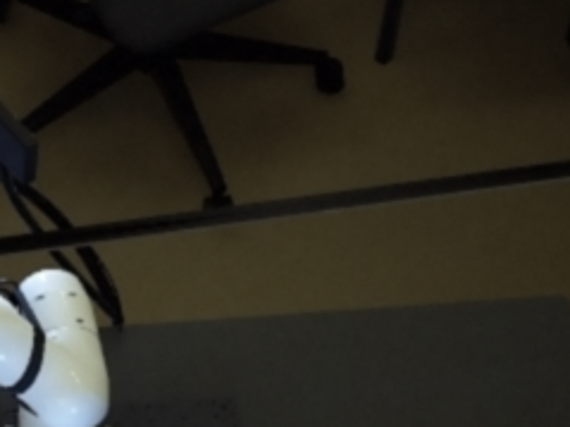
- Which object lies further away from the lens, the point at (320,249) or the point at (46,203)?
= point at (320,249)
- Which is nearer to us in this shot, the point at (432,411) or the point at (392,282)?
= point at (432,411)
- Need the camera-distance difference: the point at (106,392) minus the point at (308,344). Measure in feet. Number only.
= -2.0
